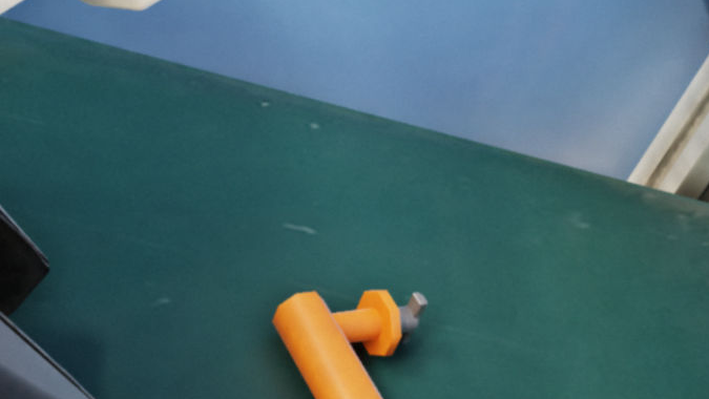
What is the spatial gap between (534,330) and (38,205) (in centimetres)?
12.9

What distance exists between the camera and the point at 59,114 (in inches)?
14.00

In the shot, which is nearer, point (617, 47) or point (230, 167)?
point (230, 167)

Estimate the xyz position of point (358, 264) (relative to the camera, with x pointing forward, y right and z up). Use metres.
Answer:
(0.356, 0.001, -0.016)

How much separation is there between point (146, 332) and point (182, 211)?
0.150 ft

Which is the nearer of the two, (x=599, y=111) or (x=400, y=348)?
(x=400, y=348)

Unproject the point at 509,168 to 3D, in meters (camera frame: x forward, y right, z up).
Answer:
(0.423, 0.047, 0.009)

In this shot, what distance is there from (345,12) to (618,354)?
16.0 centimetres

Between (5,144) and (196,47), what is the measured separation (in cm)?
14.1

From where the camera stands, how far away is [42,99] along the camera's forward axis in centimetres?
35.8

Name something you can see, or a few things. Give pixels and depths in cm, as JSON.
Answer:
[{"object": "handle", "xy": [341, 390], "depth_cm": 30.1}]

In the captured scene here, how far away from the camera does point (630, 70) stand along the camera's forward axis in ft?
1.64

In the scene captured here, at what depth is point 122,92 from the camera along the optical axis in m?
0.37

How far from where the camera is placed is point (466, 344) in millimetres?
348

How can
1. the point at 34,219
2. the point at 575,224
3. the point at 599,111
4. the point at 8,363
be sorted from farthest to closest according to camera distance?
the point at 599,111
the point at 575,224
the point at 34,219
the point at 8,363

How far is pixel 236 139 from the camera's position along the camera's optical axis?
1.241 feet

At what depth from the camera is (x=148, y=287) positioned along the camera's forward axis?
0.32 meters

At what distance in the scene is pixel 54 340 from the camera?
29.5 centimetres
